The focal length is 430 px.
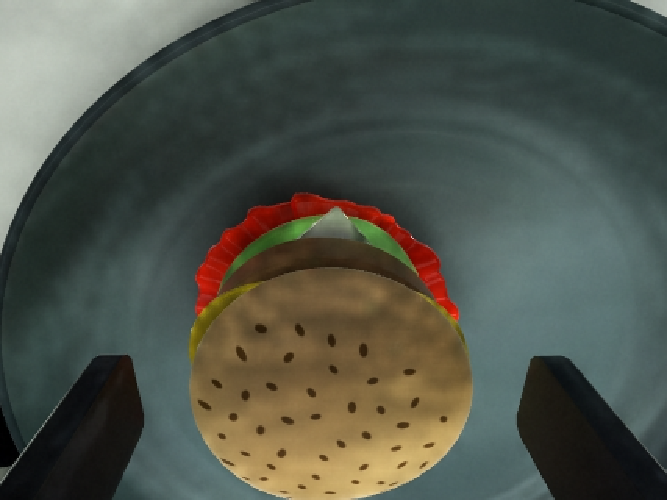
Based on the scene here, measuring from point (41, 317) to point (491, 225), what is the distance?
0.486 feet

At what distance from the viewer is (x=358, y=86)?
123 mm

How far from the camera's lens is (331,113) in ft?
0.42

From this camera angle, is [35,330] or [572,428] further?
[35,330]

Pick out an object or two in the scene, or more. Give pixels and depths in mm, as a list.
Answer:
- toy hamburger (302, 316): 87 mm

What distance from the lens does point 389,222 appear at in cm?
12.1

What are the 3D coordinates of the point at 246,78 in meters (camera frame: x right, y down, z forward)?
(-0.024, -0.046, 0.116)

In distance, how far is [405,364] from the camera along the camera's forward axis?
0.09m

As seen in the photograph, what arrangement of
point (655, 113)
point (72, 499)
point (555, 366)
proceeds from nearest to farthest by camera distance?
point (72, 499) < point (555, 366) < point (655, 113)

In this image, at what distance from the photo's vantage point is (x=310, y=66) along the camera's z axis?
0.12 metres

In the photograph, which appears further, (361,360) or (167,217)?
(167,217)

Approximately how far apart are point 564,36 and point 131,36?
116 millimetres

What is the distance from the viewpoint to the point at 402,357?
8.9 centimetres

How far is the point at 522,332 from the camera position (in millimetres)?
161

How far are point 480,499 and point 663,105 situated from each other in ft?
0.56

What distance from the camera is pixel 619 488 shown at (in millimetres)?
68

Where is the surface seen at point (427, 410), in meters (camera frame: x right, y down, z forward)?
(0.020, 0.034, 0.093)

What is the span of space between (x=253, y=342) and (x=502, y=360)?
0.371 ft
